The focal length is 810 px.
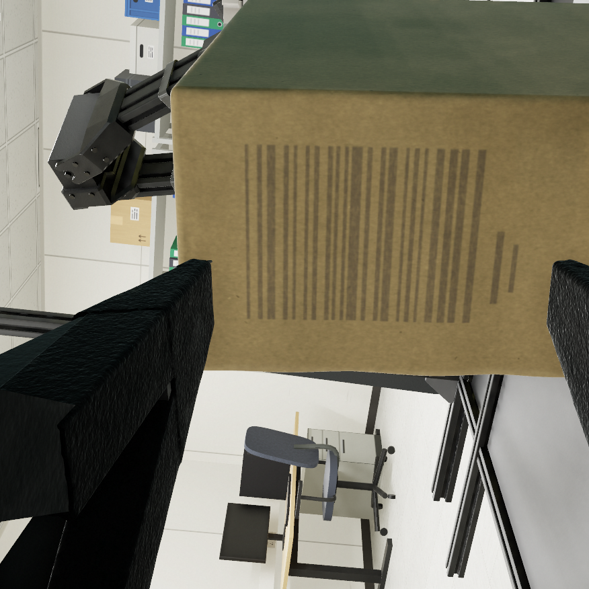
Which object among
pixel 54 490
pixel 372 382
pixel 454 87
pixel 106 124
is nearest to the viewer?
pixel 54 490

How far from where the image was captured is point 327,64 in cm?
19.8

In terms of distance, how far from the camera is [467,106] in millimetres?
169

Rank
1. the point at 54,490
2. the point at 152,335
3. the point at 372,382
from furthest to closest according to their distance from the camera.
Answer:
the point at 372,382 → the point at 152,335 → the point at 54,490

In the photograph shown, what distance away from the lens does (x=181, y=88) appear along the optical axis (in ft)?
0.557

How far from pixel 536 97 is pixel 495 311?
5.1 centimetres

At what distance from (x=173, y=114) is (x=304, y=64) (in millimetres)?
42

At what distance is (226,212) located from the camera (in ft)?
0.593

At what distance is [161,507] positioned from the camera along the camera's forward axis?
0.369 feet

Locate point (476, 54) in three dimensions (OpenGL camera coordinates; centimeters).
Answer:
(5.0, 6.6, -21.7)

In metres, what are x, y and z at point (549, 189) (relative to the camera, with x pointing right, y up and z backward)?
(0.056, 0.023, -0.176)

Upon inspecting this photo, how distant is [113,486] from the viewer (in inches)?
4.20

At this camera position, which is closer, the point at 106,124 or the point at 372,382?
the point at 106,124

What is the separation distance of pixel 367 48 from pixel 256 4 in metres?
0.117

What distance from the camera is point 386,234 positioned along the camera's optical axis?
182 mm

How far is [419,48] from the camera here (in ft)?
0.735

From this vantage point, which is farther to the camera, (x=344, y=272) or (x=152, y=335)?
(x=344, y=272)

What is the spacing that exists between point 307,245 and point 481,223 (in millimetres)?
39

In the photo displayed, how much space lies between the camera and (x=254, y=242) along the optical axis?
0.603ft

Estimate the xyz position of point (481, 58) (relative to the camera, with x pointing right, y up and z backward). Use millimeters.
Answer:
(50, 63, -211)

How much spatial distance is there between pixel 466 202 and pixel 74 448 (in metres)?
0.119

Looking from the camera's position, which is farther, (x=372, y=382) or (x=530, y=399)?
(x=372, y=382)

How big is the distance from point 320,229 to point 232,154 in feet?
0.084
